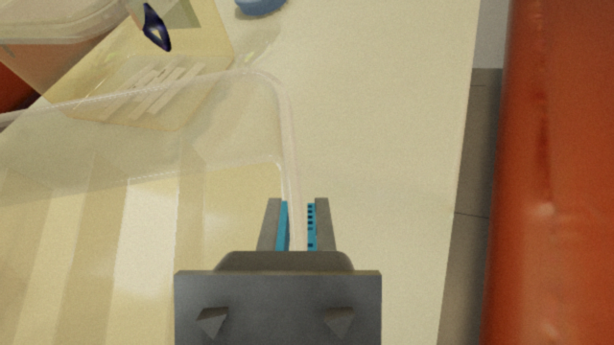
<question>Range to the surface at (289, 273) (centimeters)?</question>
<answer>Its depth is about 4 cm.</answer>
<question>What's nearer the camera in this picture, the surface at (244, 11) or the surface at (169, 48)?</question>
<answer>It's the surface at (169, 48).</answer>
<question>Which is further off, the surface at (307, 240) or the surface at (199, 331)?</question>
<answer>The surface at (307, 240) lies farther out.</answer>
<question>The surface at (311, 232) is how far from the camera (centimeters)?</question>
<answer>It's 13 cm away.</answer>
<question>What's the depth to the surface at (312, 204) (centimeters)?</question>
<answer>14 cm from the camera.</answer>
<question>What is the distance between the surface at (312, 204) and the surface at (311, 232), measured point to point (centimeters)?</question>
<answer>Close to 2 cm.</answer>
